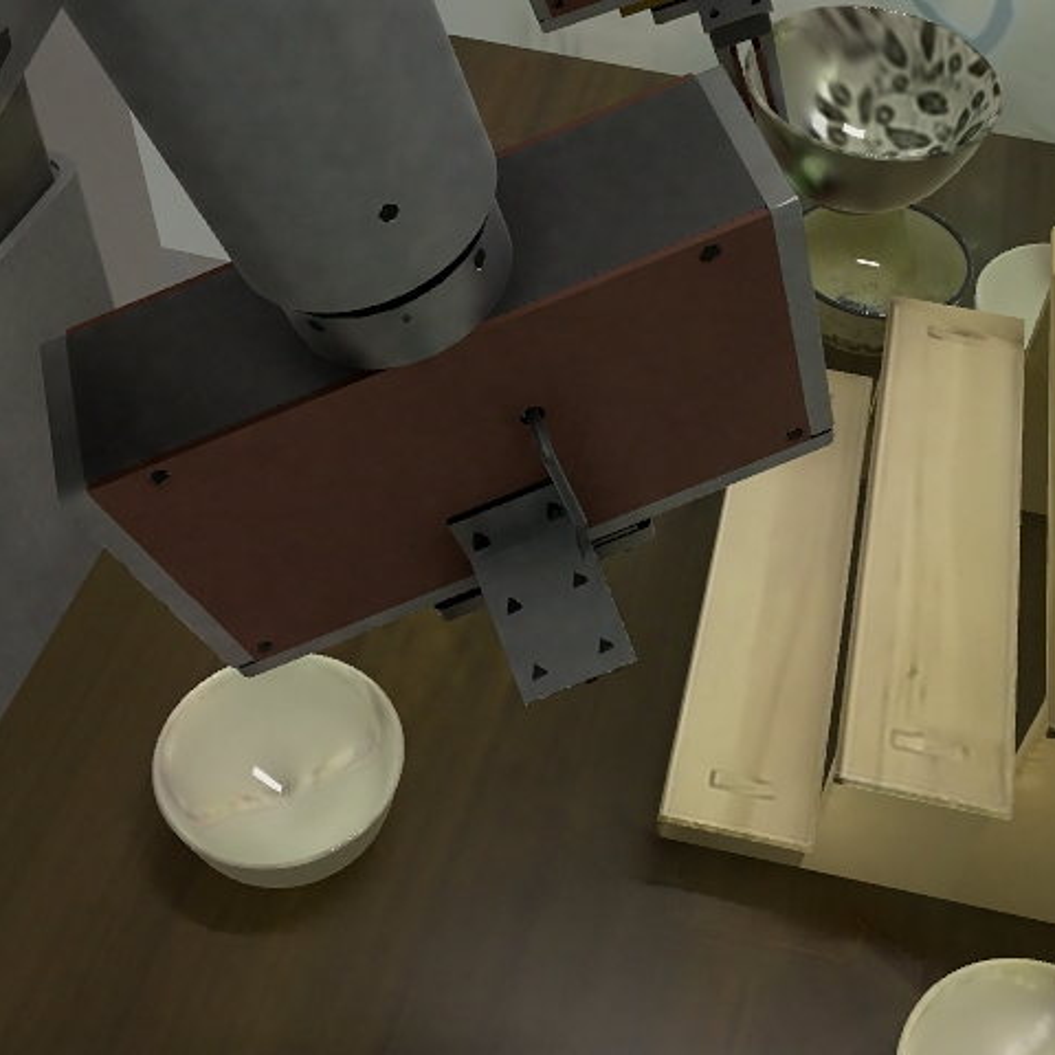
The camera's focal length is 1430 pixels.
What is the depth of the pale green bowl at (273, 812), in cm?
62.5
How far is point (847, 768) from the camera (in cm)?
55.8
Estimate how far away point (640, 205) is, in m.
0.275
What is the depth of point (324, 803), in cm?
65.3
